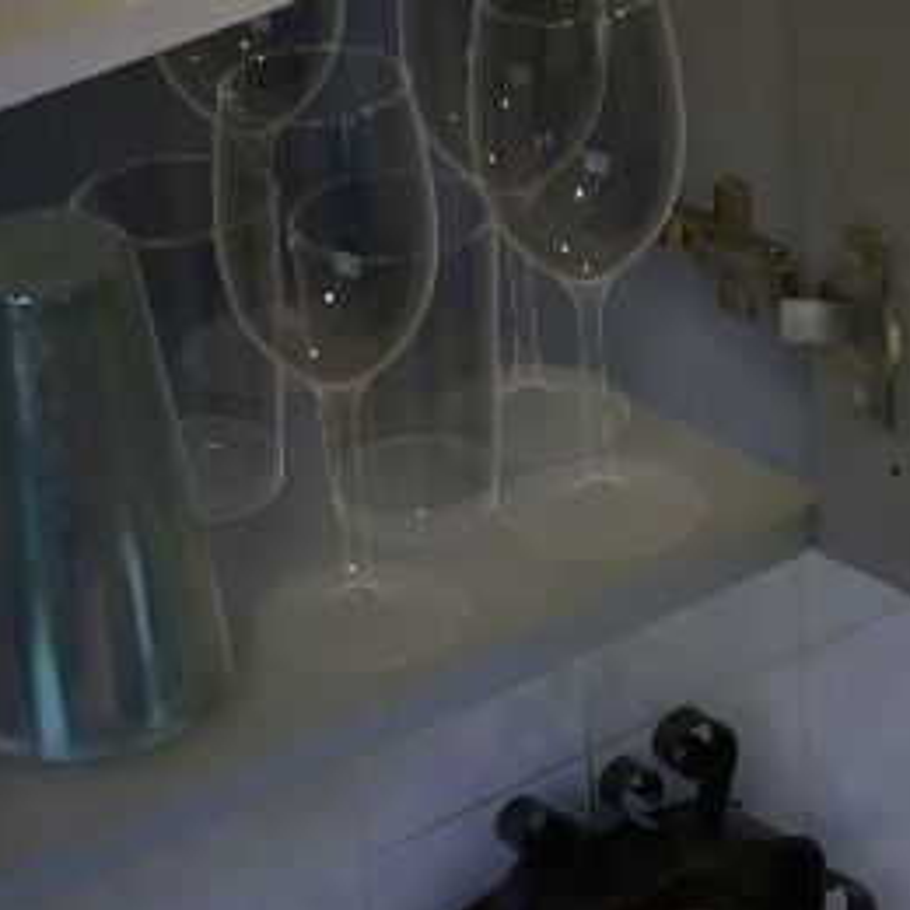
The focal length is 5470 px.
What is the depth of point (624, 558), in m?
1.725
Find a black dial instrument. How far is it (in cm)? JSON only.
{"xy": [719, 883], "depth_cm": 216.2}
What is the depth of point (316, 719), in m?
1.647
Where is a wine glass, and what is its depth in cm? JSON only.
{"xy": [596, 155], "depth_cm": 165.7}
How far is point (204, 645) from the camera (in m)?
1.644
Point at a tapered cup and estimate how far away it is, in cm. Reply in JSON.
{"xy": [36, 334], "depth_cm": 158.0}
